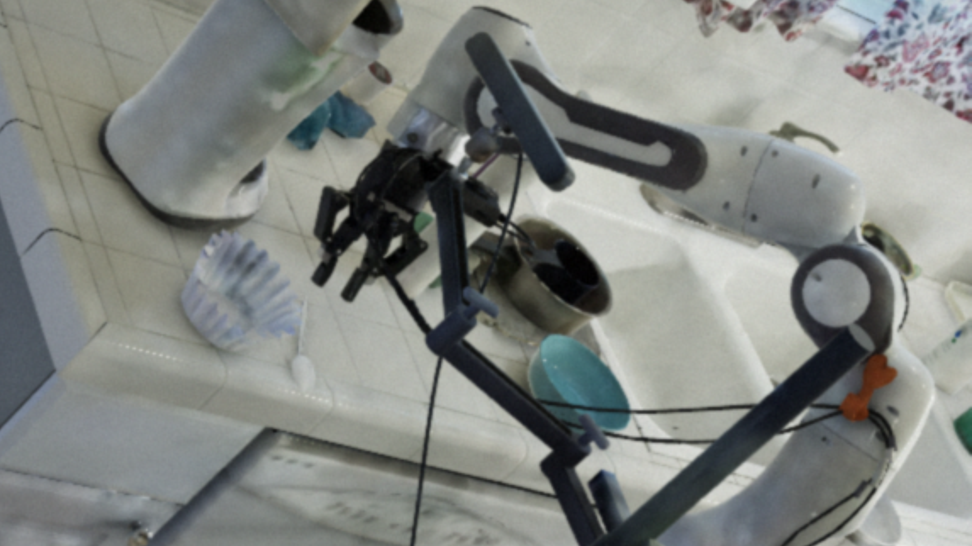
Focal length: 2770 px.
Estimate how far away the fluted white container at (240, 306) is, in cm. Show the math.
Real size ≈ 13.0 cm
Edge pixels: (196, 264), (291, 335)
Apparent size = √((291 - 196)² + (335 - 264)²) = 119 px
Distance from the camera = focal length × real size / apparent size = 2770 × 13.0 / 119 = 302.6 cm
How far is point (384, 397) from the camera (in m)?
3.083
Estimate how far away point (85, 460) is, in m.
2.934
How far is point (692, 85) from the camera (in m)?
3.854
